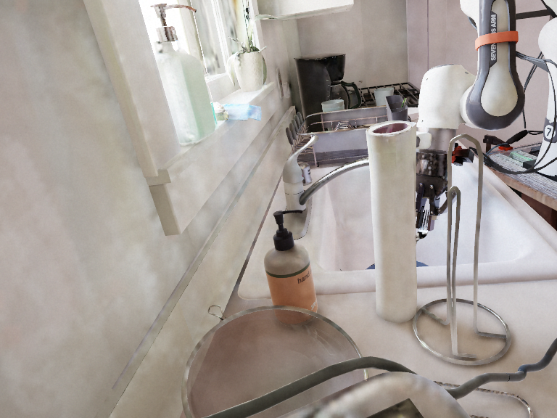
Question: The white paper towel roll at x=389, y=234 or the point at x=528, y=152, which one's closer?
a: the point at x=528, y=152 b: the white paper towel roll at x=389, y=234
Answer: b

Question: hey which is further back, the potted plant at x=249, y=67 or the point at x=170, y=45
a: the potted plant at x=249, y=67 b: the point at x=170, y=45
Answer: a

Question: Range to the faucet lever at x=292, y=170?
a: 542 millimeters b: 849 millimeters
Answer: b

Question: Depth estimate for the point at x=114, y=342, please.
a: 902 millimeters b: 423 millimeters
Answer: b

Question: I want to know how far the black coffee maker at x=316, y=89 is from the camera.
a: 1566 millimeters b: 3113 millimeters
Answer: a

